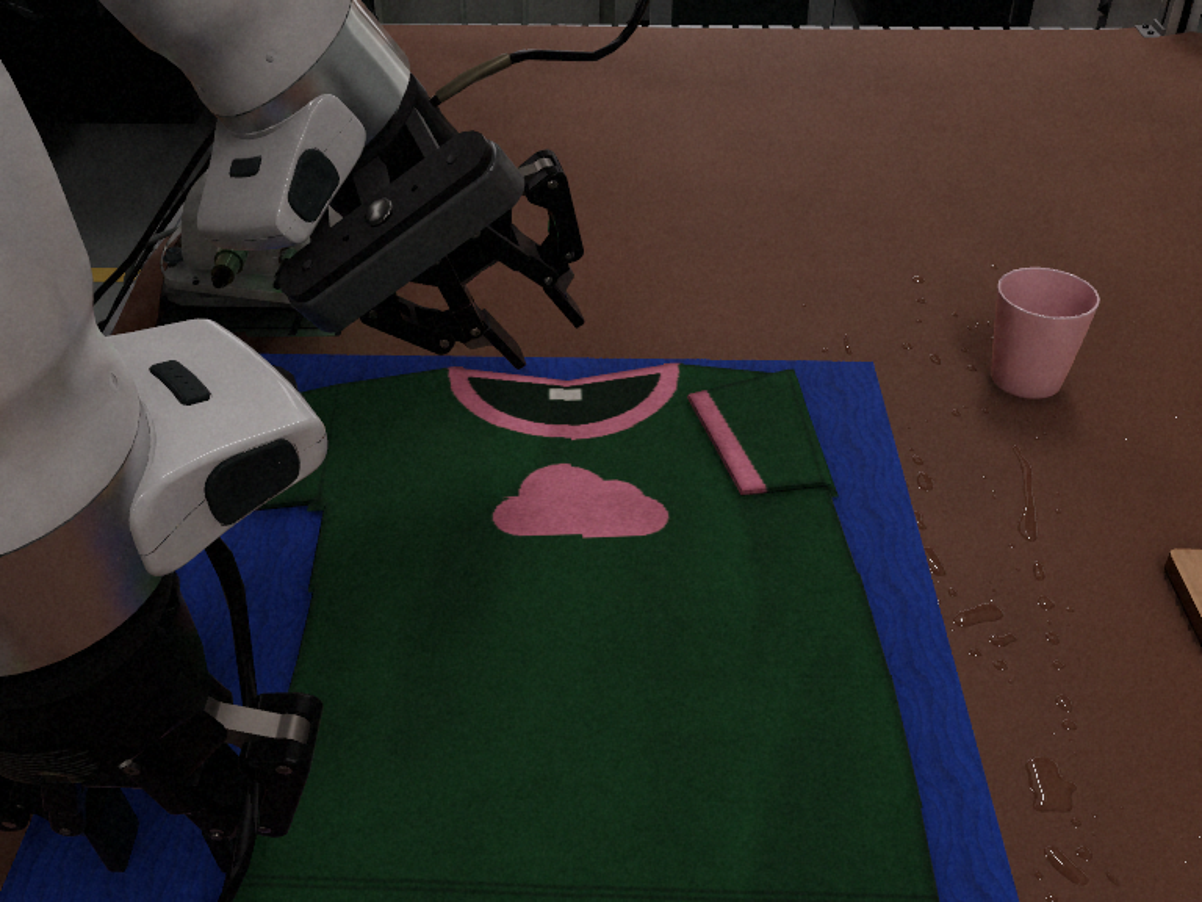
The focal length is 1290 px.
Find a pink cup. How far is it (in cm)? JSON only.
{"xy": [1029, 364], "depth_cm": 102.0}
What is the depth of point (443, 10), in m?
2.37
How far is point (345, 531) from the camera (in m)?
0.75
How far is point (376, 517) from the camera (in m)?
0.76
